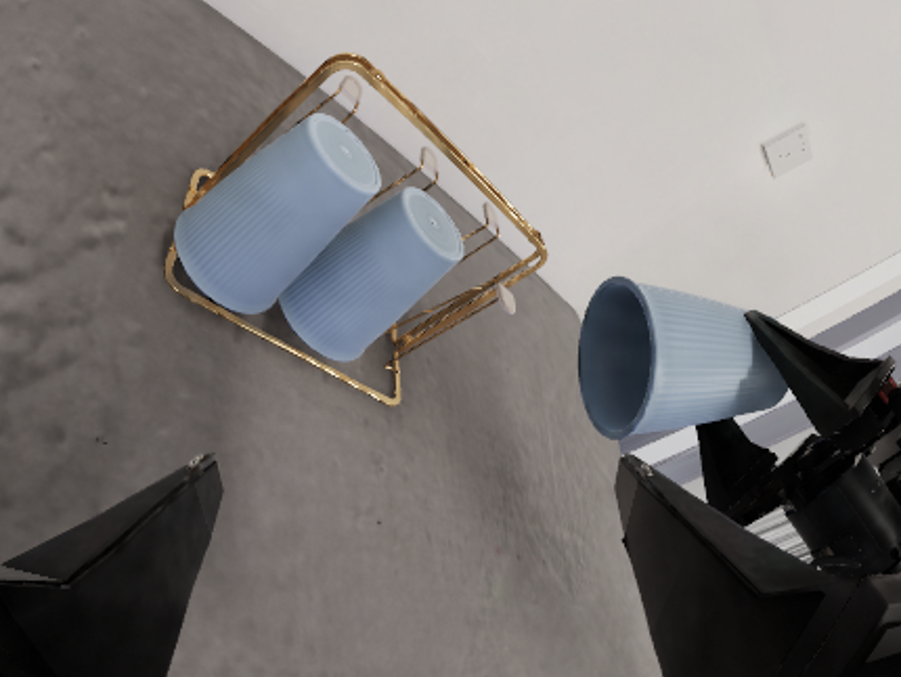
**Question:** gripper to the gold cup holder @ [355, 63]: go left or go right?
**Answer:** Looks like left.

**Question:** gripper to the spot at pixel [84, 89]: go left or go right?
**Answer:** Looks like left.

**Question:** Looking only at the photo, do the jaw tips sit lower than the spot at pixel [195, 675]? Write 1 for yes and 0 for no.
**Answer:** 0.

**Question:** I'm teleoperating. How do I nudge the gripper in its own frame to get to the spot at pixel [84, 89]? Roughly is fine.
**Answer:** It's 0.26 metres to the left, 0.13 metres up and 0.29 metres forward in the gripper's frame.

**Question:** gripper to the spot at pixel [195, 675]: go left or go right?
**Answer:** Looks like left.

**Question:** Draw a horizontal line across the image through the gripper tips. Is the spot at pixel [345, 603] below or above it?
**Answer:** The spot at pixel [345, 603] appears below the gripper tips in the image.

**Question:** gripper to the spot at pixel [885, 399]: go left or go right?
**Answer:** Looks like right.

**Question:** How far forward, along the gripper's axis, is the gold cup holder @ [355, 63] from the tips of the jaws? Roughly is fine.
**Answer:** 0.24 metres.

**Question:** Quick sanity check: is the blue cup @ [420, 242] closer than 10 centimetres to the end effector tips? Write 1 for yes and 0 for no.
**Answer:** 0

